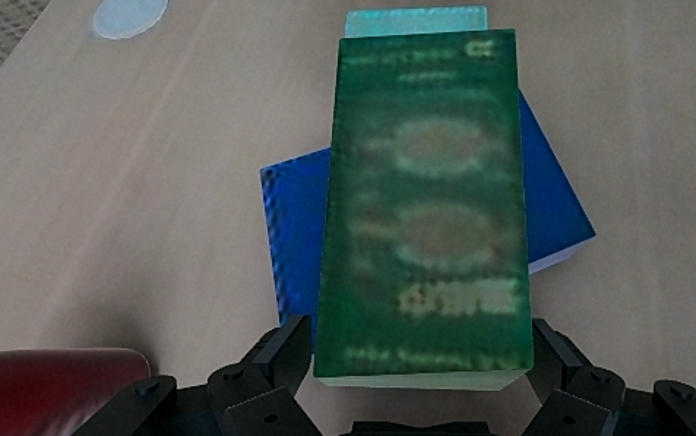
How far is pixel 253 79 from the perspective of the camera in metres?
0.305

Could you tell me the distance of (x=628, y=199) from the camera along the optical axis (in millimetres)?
182

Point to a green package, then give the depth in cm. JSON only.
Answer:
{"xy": [401, 272], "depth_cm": 12.8}

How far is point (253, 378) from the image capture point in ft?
0.335

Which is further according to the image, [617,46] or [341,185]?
[617,46]

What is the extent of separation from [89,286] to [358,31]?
241 millimetres

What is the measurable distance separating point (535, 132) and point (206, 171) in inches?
9.03

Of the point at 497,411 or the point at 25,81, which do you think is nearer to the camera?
the point at 497,411

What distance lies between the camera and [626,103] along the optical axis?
7.91 inches

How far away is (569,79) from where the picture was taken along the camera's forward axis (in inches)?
8.66

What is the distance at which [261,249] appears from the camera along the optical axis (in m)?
0.248

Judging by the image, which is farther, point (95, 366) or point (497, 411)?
point (95, 366)

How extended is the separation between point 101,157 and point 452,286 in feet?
0.992

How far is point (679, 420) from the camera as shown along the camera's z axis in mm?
67

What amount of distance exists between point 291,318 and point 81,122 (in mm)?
296

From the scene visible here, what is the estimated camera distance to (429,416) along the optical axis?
18.3 cm

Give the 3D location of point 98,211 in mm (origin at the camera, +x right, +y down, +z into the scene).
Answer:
(-167, -6, 299)

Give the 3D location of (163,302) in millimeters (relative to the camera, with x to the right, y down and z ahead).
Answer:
(-108, 53, 256)
